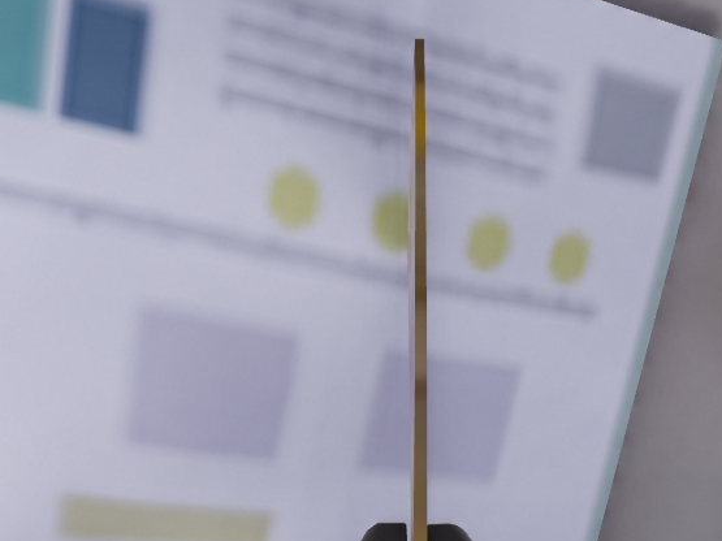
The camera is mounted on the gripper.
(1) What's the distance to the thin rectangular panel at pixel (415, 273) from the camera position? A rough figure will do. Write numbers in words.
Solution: Twelve centimetres
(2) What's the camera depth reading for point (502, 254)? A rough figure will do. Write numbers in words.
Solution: Eighteen centimetres
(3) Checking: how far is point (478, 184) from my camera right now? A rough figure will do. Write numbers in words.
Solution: Seventeen centimetres
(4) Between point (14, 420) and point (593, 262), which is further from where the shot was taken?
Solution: Point (593, 262)
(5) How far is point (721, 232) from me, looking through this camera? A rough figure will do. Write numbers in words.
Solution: Nineteen centimetres
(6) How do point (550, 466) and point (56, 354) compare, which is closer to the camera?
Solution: Point (56, 354)
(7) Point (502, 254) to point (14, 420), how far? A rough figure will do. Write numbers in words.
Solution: Seven centimetres
